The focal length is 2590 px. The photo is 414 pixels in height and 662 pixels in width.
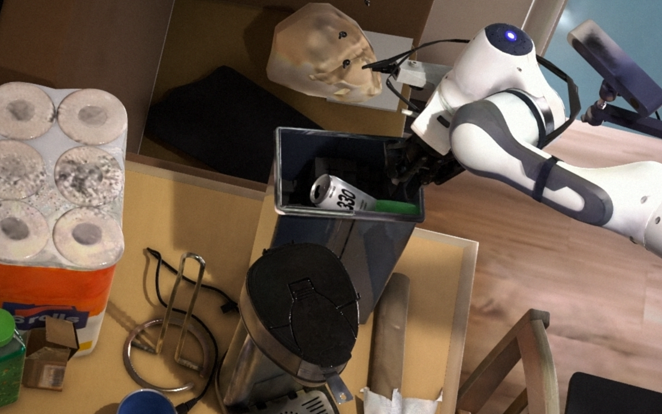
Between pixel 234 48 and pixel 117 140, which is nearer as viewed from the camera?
pixel 117 140

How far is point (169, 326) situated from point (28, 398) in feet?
0.853

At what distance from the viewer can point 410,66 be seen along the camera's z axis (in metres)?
3.695

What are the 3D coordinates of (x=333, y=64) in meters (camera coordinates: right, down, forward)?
(0.005, -0.251, 4.566)

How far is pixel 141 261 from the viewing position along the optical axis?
4.136m

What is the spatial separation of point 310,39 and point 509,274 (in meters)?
0.856

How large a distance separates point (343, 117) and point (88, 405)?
964mm

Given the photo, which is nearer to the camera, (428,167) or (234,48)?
(428,167)

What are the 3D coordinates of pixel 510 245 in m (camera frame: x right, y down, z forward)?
(0.363, 0.077, 5.226)

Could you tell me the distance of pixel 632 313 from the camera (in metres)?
5.192

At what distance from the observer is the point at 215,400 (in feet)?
13.209

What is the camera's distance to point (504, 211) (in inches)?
207.39

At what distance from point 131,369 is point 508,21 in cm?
131.9

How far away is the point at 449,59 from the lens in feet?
16.777

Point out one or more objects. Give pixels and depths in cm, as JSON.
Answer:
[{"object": "coffee machine", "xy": [290, 405], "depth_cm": 402.1}, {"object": "chair", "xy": [501, 360], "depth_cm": 420.0}, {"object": "brown cardboard tube", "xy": [384, 413], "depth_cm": 401.0}, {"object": "small cardboard box", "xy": [40, 357], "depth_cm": 389.6}]

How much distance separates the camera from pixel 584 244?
526.0 centimetres

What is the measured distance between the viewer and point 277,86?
15.557ft

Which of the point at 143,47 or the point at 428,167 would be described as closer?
the point at 428,167
